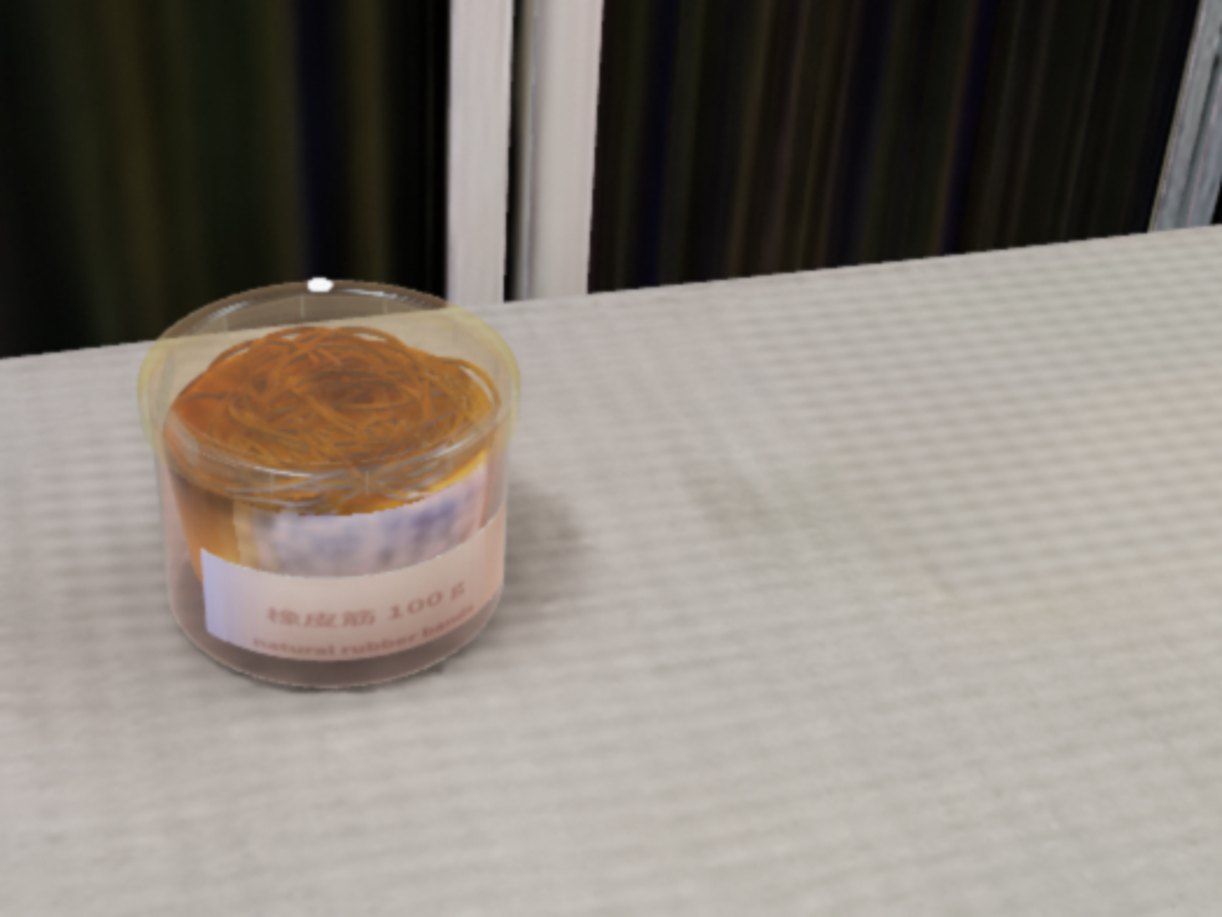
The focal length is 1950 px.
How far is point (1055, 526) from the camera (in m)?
0.512
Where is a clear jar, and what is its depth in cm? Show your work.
Location: (430, 589)
Edge pixels: (165, 572), (503, 565)
Apparent size = sqrt((503 - 165)^2 + (572 - 565)^2) = 338 px
Real size ≈ 7.4 cm
Distance = focal length * real size / apparent size = 1950 * 7.4 / 338 = 42.7 cm
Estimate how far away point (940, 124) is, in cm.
98.3
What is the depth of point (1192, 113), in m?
1.155
